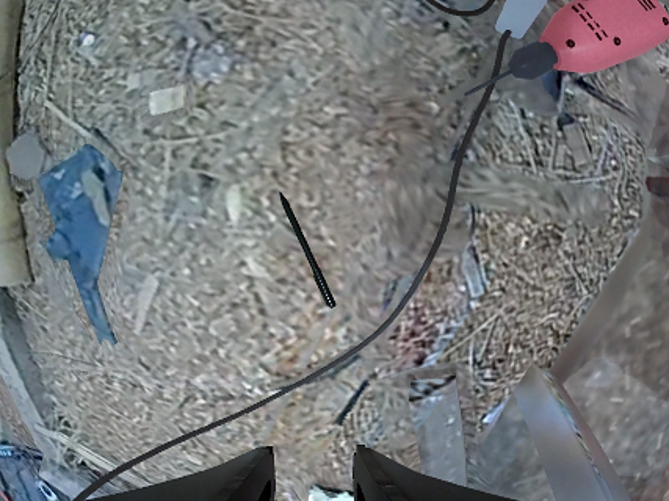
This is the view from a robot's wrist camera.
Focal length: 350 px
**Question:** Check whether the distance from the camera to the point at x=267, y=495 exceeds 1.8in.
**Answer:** yes

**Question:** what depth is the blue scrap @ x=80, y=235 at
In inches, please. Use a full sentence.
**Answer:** From where the picture was taken, the blue scrap @ x=80, y=235 is about 16.8in away.

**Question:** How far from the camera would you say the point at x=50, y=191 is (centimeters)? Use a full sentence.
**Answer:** The distance between the lens and the point at x=50, y=191 is 42.6cm.

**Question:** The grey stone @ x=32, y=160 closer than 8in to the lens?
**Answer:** no

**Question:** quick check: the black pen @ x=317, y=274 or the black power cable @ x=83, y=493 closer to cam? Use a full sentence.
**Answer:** Looking at the black pen @ x=317, y=274 and the black power cable @ x=83, y=493, the camera sits closer to the black power cable.

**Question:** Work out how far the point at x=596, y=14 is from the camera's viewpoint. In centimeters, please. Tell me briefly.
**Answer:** From the lens, the point at x=596, y=14 is about 20.9cm away.

